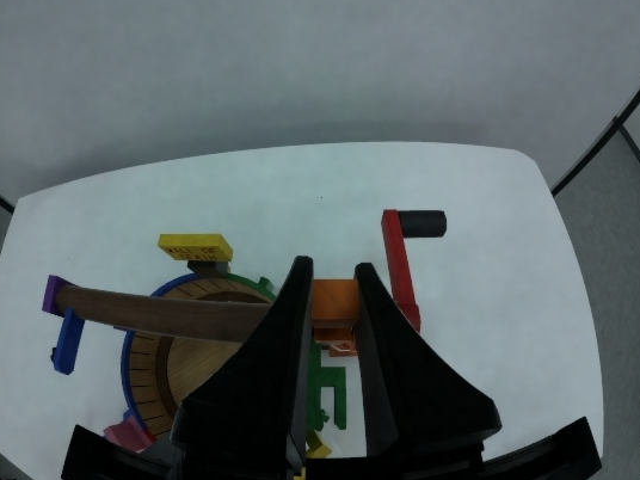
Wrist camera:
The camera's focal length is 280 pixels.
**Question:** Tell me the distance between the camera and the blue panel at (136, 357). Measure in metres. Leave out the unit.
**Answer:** 0.226

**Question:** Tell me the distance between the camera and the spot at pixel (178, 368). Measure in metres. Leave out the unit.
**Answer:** 0.273

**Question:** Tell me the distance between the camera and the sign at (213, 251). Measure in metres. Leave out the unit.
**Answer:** 0.198

